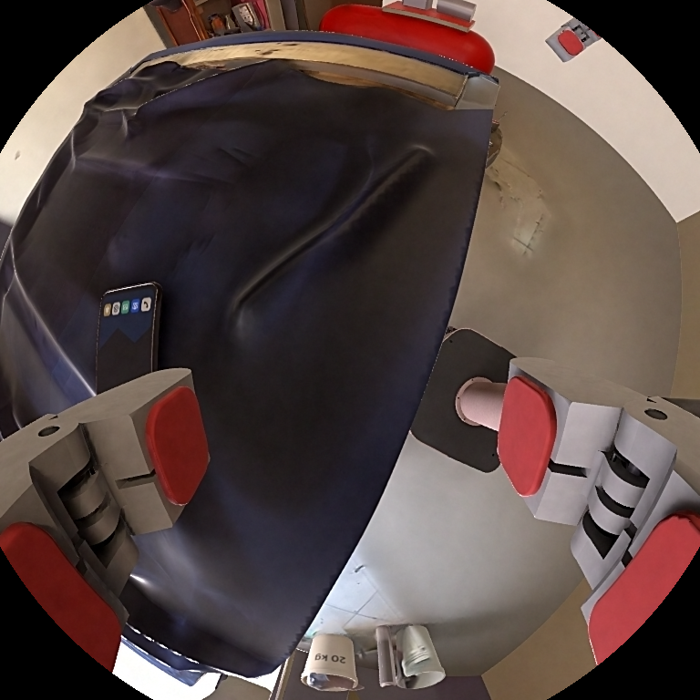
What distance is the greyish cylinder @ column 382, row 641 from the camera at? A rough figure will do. around 100 cm
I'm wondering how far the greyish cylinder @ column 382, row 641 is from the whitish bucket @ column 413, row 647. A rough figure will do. around 20 cm
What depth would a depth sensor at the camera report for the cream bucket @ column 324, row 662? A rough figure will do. around 87 cm
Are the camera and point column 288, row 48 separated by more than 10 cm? yes
